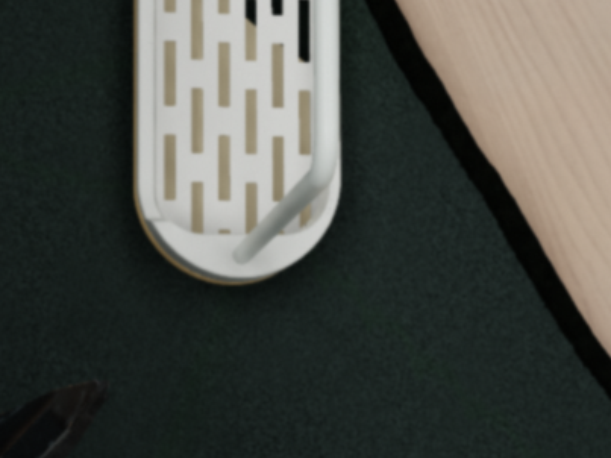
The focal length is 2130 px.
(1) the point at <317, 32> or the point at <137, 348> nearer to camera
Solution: the point at <317, 32>
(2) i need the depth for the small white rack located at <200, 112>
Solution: approximately 71.0cm
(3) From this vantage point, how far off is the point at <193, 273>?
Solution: approximately 69.8cm
